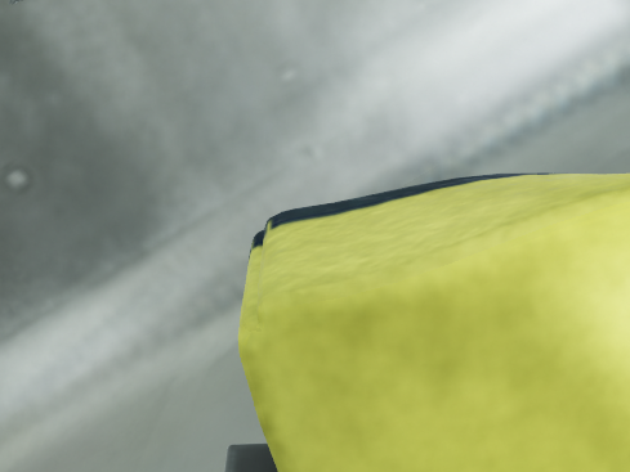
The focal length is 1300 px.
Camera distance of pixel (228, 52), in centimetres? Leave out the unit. 37.5
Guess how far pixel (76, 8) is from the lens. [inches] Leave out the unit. 14.6
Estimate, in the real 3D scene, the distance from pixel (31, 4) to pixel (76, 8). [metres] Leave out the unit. 0.013
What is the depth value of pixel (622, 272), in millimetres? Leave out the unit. 133
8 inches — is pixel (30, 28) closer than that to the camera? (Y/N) N
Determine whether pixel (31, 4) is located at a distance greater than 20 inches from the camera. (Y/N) N
